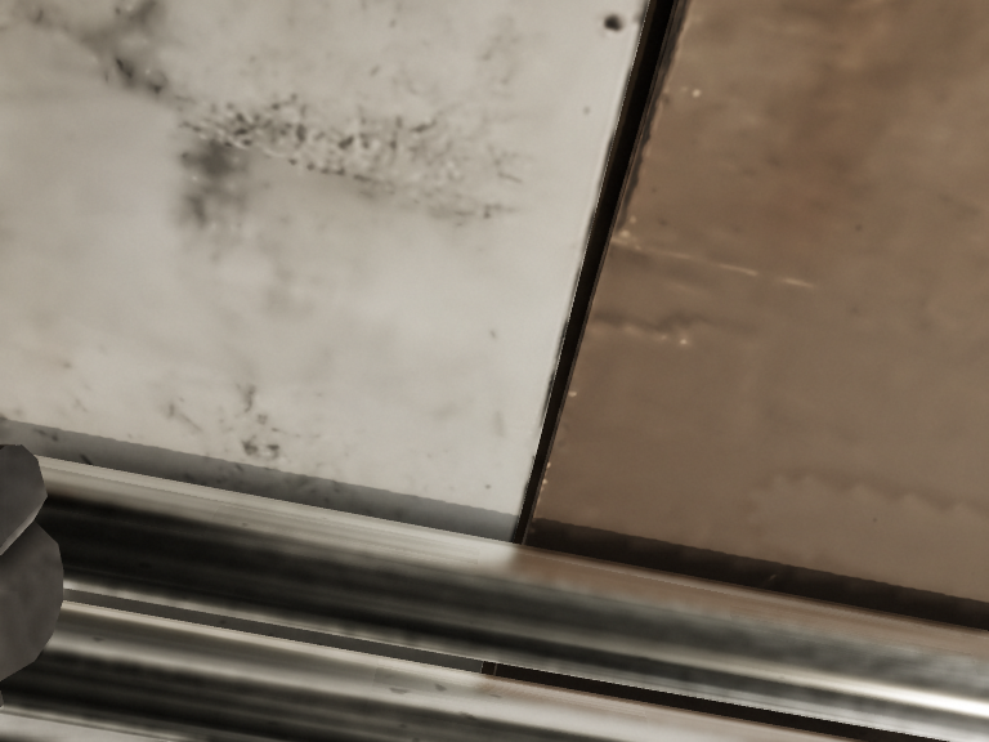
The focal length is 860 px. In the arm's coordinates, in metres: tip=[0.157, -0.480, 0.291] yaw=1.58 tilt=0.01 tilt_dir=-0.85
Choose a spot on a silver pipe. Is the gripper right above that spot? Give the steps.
Silver pipe: pixel (737, 660)
Where the gripper would land: (506, 126)
Offset right in the image ~ 0.101 m
Offset up in the image ~ -0.219 m
Image right, in the arm's axes = (cos(yaw), sin(yaw)) = (cos(1.58), sin(1.58)) = (-0.009, 1.000)
Image up, in the arm's axes = (-sin(yaw), cos(yaw)) = (-1.000, -0.009)
Move = offset right * image right + offset up * image up = 0.101 * (-0.009, 1.000) + (-0.219) * (-1.000, -0.009) = (0.218, 0.103) m
New position = tip + move = (0.157, -0.480) + (0.218, 0.103) = (0.375, -0.377) m
Length of the move = sqrt(0.218**2 + 0.103**2) = 0.241 m
Lined up (within 0.02 m)? 0.241 >= 0.02, so no
